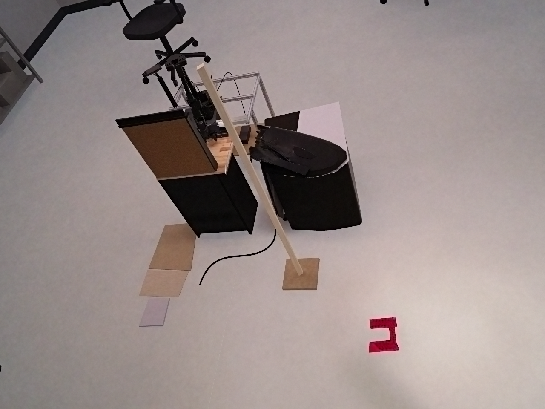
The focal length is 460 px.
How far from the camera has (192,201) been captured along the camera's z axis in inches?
99.09

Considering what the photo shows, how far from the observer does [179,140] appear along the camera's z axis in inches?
85.10

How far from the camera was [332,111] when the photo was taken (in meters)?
2.408

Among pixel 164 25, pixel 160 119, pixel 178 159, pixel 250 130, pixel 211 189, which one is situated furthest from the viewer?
pixel 164 25

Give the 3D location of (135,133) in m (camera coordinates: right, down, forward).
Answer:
(-0.638, -0.331, 2.168)

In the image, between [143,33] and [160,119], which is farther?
[143,33]

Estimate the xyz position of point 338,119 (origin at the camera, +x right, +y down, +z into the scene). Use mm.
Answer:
(333, -428, 2355)

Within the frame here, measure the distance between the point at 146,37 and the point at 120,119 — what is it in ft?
6.191

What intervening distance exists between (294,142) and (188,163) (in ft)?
1.734

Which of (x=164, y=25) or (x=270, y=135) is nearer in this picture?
(x=270, y=135)

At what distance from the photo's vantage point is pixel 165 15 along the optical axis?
3795mm

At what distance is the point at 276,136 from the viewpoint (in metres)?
2.320

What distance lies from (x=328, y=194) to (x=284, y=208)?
0.279 meters

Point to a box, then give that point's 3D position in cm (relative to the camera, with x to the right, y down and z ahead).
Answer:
(306,206), at (17.9, 1.0, 242.6)

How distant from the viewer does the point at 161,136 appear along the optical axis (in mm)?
2153

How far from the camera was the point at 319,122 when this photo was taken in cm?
238.4

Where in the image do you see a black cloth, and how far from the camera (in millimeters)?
[311,157], 2191 millimeters

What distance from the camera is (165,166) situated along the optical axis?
91.43 inches

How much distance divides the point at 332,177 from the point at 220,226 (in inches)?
30.22
